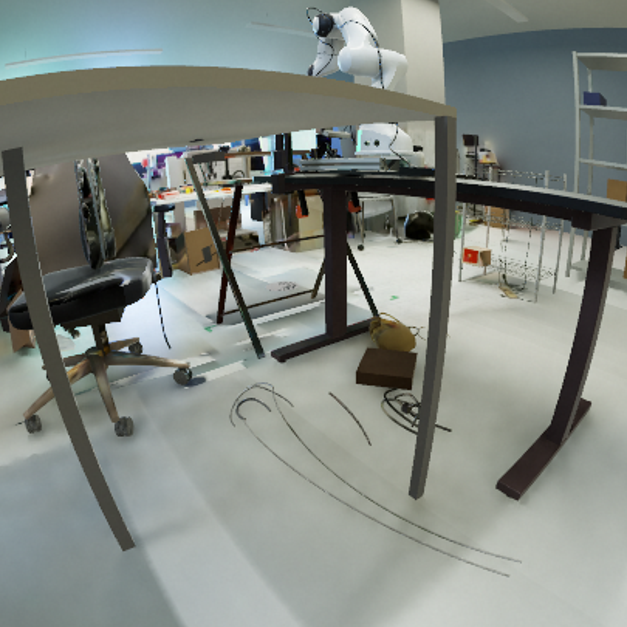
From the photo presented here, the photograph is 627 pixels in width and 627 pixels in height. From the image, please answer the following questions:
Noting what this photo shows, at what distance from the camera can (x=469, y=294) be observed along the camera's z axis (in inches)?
92.44

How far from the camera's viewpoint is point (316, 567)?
712mm

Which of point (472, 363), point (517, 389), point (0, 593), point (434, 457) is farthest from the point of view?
point (472, 363)

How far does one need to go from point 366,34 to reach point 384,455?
1342 millimetres

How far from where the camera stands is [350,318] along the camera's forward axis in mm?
2030

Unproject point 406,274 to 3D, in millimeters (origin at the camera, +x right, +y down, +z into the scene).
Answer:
(649, -274, 2795)

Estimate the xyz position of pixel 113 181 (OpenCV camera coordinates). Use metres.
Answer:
(-0.754, -0.512, 1.370)

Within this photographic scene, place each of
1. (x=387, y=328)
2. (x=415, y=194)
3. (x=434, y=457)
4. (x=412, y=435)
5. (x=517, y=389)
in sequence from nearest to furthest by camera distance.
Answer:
(x=434, y=457) → (x=412, y=435) → (x=415, y=194) → (x=517, y=389) → (x=387, y=328)

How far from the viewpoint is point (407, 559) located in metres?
0.716

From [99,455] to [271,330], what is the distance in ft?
3.383

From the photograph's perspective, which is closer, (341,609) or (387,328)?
(341,609)

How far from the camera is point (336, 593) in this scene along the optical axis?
0.649 meters

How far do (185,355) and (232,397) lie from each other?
0.442 metres

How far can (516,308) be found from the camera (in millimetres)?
2107

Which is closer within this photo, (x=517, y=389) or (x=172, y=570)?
(x=172, y=570)

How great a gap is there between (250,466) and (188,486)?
6.90 inches

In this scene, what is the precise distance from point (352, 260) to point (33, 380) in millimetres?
1622

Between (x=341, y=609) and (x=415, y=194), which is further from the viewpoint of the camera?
(x=415, y=194)

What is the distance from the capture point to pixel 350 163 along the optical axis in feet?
4.226

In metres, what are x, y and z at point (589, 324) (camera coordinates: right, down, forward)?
(0.674, 0.015, 0.839)

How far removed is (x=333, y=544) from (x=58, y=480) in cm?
78.5

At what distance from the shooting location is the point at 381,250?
3.624 metres

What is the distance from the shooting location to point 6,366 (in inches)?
63.73
